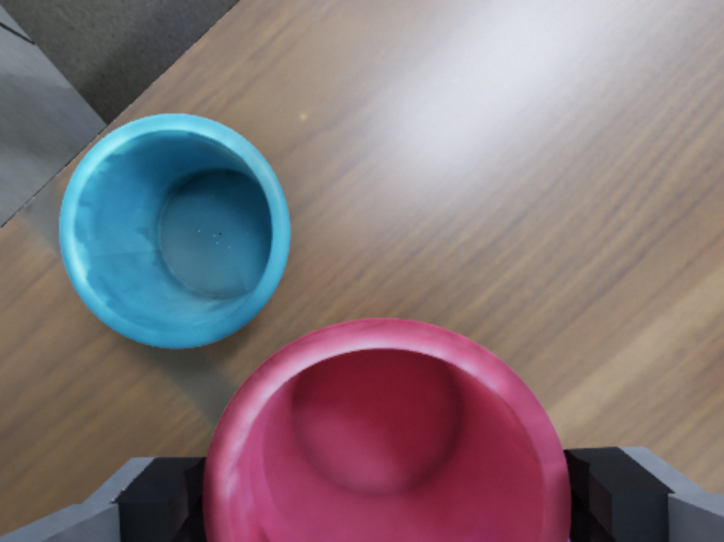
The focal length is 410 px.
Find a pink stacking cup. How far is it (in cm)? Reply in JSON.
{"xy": [297, 498], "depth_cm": 10.7}
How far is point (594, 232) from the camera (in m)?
0.170
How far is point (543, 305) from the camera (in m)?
0.171
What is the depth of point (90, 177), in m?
0.132
